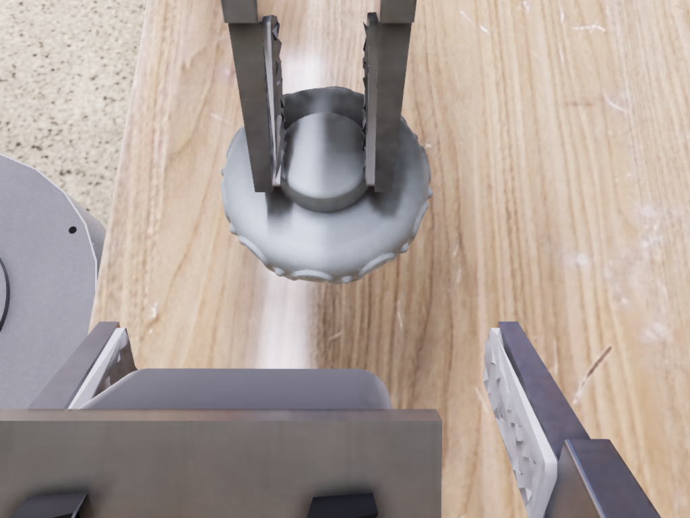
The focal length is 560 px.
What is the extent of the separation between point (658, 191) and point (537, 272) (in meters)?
0.091

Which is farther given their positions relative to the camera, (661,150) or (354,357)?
(661,150)

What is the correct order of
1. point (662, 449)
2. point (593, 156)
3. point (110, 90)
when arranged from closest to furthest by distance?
point (662, 449) < point (593, 156) < point (110, 90)

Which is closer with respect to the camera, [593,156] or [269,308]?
[269,308]

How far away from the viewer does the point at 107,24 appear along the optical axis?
141.8cm

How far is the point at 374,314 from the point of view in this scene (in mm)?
308

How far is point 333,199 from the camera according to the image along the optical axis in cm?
14.5

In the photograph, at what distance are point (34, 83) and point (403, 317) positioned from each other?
140.2cm

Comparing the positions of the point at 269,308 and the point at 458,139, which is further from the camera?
the point at 458,139

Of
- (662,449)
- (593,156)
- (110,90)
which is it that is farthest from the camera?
(110,90)

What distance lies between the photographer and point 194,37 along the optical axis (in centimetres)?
36.4

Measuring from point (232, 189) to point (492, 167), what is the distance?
219mm

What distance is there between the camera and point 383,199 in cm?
15.3

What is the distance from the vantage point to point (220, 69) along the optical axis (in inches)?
14.04

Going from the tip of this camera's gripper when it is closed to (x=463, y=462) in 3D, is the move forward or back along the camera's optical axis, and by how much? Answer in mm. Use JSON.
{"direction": "forward", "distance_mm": 158}

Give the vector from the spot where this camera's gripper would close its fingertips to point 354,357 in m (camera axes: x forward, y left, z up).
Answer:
(0.174, -0.013, -0.032)

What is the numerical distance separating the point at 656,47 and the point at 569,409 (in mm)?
348

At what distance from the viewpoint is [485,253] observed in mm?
319

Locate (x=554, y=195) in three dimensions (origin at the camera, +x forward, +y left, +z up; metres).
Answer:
(0.330, -0.124, 0.038)

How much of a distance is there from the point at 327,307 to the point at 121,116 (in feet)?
3.979

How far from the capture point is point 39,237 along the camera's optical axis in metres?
0.876

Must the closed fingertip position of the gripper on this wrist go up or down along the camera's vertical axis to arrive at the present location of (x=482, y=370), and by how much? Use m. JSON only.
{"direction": "down", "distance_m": 0.038}

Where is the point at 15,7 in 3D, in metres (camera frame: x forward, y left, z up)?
(1.436, 0.848, 0.649)

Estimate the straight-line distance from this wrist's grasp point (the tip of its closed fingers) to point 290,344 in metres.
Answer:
0.180

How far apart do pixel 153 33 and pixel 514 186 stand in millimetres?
251

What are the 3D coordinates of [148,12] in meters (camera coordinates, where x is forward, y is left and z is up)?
(0.370, 0.130, 0.164)

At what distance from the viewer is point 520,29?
365 mm
